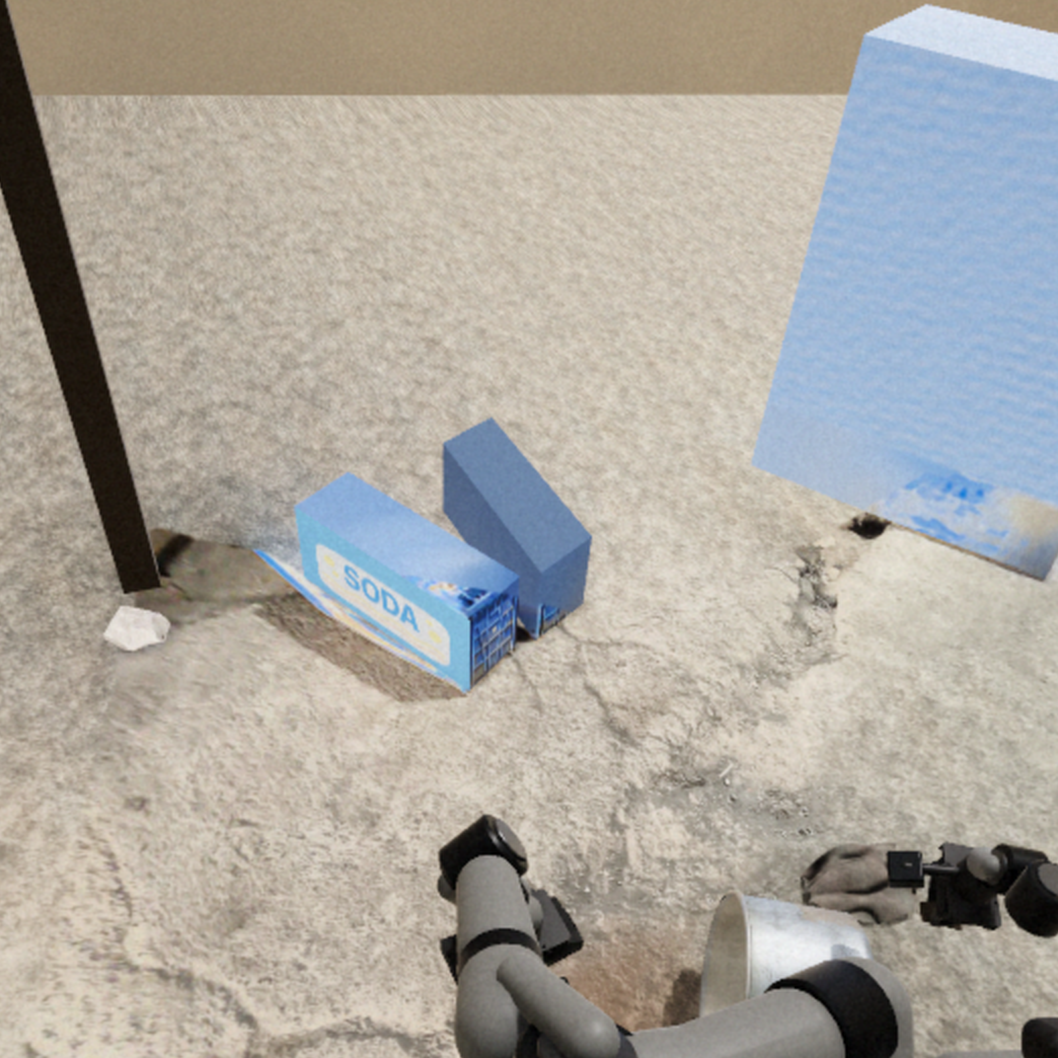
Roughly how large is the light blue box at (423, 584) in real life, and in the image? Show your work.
Physical size ≈ 50.0 cm
Opposite edges: (302, 501), (512, 646)
Size in pixels = √((512 - 302)² + (646 - 501)²) = 255 px
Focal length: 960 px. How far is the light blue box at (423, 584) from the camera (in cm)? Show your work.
Depth = focal length × physical size / size in pixels = 960 × 50.0 / 255 = 188.2 cm
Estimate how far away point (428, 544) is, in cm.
181.9
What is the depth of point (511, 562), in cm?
191.3
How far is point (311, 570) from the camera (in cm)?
195.2
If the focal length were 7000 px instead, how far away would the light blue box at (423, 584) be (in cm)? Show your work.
Depth = focal length × physical size / size in pixels = 7000 × 50.0 / 255 = 1372.5 cm
